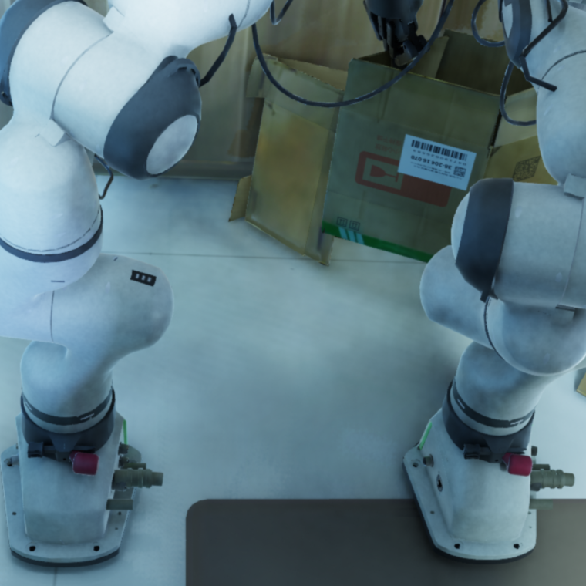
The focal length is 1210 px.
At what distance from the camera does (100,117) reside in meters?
1.094

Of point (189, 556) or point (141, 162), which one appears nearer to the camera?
point (141, 162)

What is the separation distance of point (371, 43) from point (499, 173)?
34.5cm

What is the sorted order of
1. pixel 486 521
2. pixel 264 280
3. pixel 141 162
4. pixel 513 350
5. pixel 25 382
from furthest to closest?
pixel 264 280 > pixel 486 521 > pixel 25 382 > pixel 513 350 > pixel 141 162

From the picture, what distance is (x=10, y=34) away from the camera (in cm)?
112.3

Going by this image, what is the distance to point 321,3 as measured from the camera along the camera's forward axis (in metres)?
1.807

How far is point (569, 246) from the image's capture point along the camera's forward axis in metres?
1.079

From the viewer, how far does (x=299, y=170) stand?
1.894 meters

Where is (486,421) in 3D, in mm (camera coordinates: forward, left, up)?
(1542, -246, -163)

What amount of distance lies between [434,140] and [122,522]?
65.0cm

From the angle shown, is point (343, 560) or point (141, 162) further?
point (343, 560)

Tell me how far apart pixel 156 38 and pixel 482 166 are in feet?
2.129

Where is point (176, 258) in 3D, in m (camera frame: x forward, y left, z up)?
(1.949, 0.187, 0.055)

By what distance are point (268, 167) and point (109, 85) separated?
85.0cm

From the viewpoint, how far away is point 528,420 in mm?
1574

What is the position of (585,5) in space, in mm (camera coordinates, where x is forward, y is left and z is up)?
(1433, -348, 342)

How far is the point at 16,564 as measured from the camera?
1.561 metres

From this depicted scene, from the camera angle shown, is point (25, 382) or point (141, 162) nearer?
point (141, 162)

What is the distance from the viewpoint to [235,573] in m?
1.578

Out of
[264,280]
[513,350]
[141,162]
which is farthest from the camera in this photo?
[264,280]

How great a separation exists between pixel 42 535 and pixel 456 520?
53.1 centimetres

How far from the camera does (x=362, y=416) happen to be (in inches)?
69.75

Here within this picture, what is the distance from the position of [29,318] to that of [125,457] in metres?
0.332
